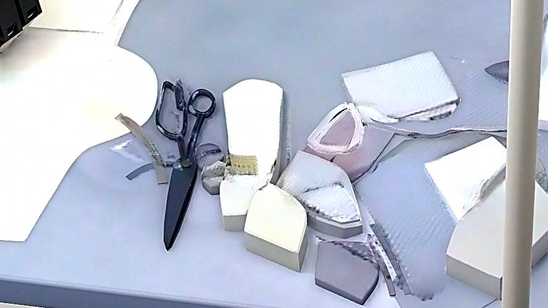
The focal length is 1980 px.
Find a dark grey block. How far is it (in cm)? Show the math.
Pixel: (342, 266)
Endpoints: (315, 268), (378, 275)
Size in pixels = √((378 − 315)² + (275 − 268)²) = 63 px
Actual size ≈ 6.7 cm
Depth = focal length × actual size / size in pixels = 1980 × 6.7 / 63 = 210.6 cm
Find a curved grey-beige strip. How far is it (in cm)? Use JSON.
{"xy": [149, 146], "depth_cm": 221.8}
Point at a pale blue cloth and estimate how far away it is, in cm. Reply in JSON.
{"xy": [412, 230], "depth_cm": 212.6}
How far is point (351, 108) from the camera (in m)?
2.248
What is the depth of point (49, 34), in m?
2.344
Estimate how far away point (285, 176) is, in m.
2.159
